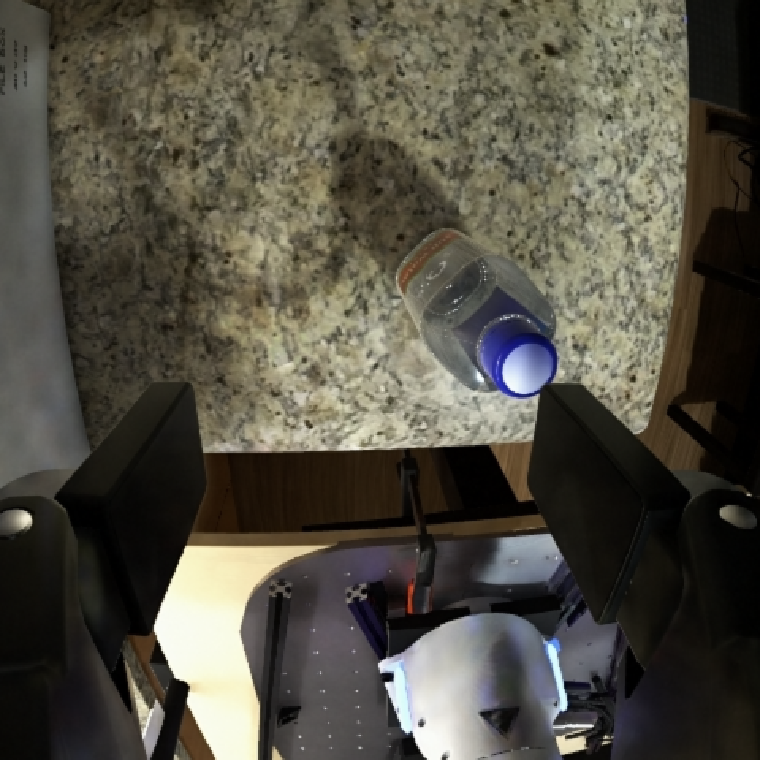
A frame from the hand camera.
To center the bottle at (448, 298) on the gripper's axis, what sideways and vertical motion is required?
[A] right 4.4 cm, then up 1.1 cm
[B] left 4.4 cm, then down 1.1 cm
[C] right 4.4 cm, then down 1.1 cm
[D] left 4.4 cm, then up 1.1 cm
[C] right 4.4 cm, then down 1.1 cm
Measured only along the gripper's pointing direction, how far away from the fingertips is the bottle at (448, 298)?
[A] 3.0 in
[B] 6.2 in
[B] 6.2 in
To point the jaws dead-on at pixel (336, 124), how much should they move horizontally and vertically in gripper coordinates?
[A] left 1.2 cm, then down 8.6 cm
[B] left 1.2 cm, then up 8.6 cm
[B] left 1.2 cm, then up 8.6 cm
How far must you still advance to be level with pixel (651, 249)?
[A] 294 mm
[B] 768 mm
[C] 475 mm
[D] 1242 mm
[A] 294 mm
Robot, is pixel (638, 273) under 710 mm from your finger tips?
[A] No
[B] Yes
[B] Yes
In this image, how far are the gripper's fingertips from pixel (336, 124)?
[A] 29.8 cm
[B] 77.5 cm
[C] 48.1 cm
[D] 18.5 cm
[A] 29.8 cm
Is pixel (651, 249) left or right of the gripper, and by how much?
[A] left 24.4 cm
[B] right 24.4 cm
[B] right 24.4 cm
